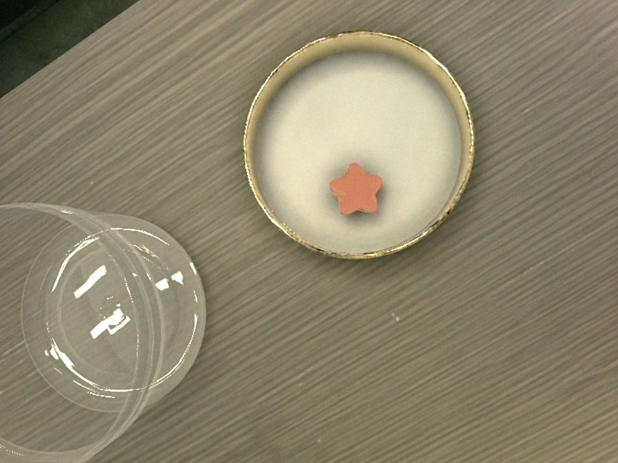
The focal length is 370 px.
Tell me how far into the scene the pink star candy near <356, 180> sits, measured from the camera. In inches, please. Return JSON.
=> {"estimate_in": 5.6}
Q: distance between the round jar lid near <328, 122> and the spot at <492, 213>? In inches, please. Return JSON.
=> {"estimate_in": 2.9}
The pink star candy near <356, 180> and the spot at <424, 7>: distance? In inches, please. Return JSON.
=> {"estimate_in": 3.0}
I'd like the distance from the camera to the round jar lid near <328, 122>. In inches, please. Return JSON.
=> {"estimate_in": 5.9}
Depth reading at the spot at <492, 213>? In inches, please. Return JSON.
=> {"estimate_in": 5.7}
Using depth, how far is the spot at <314, 376> from the spot at <401, 322>? In inches, please. Return JSON.
=> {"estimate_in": 1.6}
What's the distance from my viewpoint to the spot at <401, 322>? In inches, please. Return JSON.
=> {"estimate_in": 5.8}
